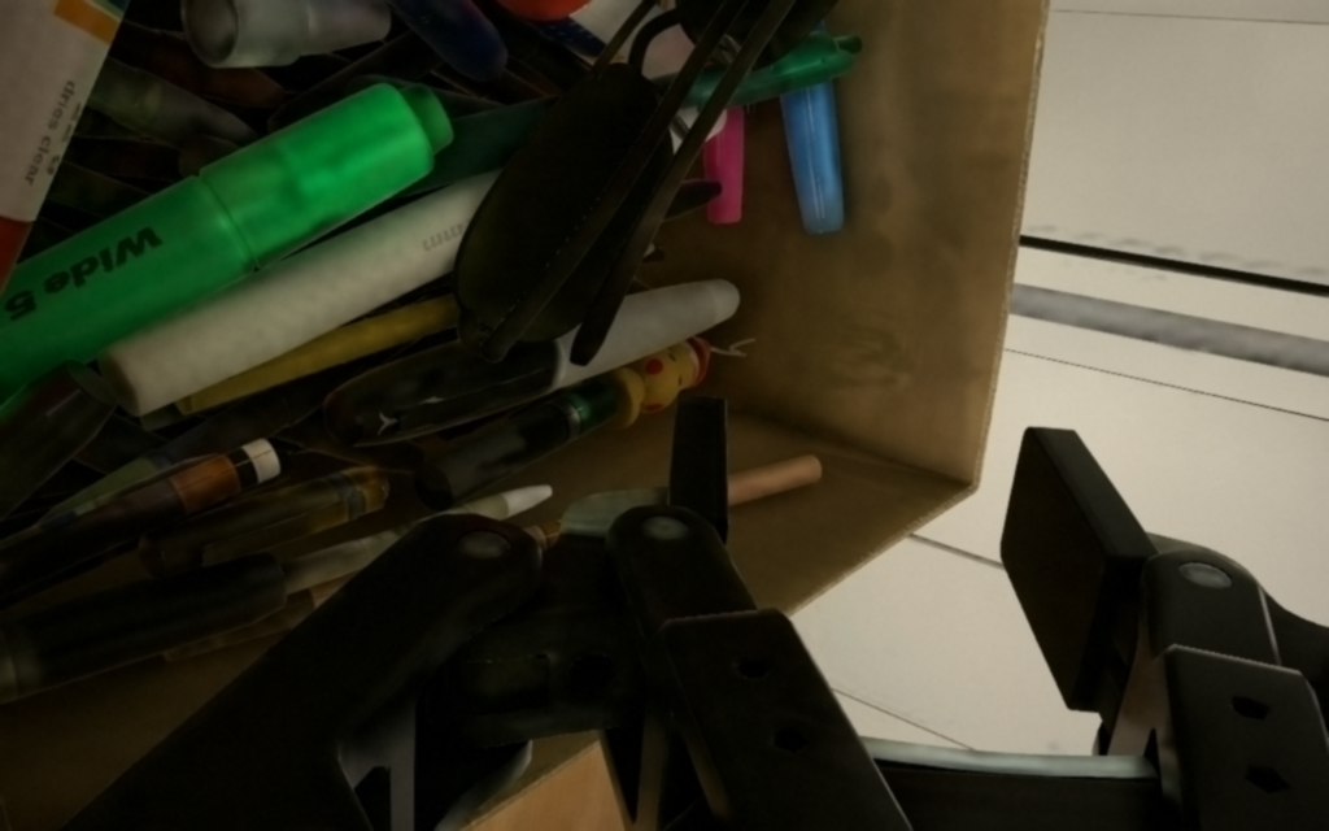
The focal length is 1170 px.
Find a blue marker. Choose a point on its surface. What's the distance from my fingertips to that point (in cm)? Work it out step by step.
Where the fingertips would meet: pixel (864, 470), depth ~ 17.1 cm
Blue marker: pixel (815, 181), depth ~ 28.2 cm
Ahead = object depth - fingertip depth = 28.2 - 17.1 = 11.1 cm
Right of the fingertips ~ 0.7 cm
Down from the fingertips ~ -6.4 cm
Distance = sqrt(ahead**2 + right**2 + down**2) = sqrt(11.1**2 + 0.7**2 + (-6.4)**2) = 12.8 cm
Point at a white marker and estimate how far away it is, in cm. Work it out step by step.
Pixel: (399, 259)
Edges: (111, 388), (472, 216)
Span in the image = sqrt((472 - 111)**2 + (388 - 216)**2) = 400 px
True span ~ 6.8 cm
Distance = focal length * true span / span in the image = 1170 * 6.8 / 400 = 19.9 cm
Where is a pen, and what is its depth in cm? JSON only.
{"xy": [522, 434], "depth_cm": 25.5}
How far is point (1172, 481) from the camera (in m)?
1.955
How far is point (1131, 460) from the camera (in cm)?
199.5
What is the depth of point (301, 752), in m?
0.089
